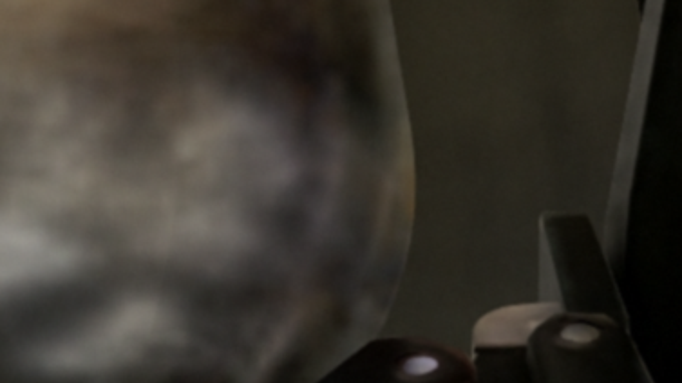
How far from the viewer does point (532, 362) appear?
122 millimetres

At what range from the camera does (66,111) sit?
0.10 meters

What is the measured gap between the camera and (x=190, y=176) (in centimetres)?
11.1

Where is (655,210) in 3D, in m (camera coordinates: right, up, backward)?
(0.043, -0.003, -0.150)

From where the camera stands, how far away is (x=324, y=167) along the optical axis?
4.99 inches

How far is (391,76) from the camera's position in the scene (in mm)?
150

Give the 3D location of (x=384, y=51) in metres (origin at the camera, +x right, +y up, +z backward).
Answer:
(0.006, 0.019, -0.149)

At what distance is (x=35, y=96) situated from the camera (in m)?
0.10

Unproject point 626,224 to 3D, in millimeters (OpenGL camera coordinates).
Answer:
(39, -5, -152)

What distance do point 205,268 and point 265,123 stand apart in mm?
16

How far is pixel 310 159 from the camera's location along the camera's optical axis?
0.408 ft

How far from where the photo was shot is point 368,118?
0.449ft

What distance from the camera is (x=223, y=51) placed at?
0.12 m
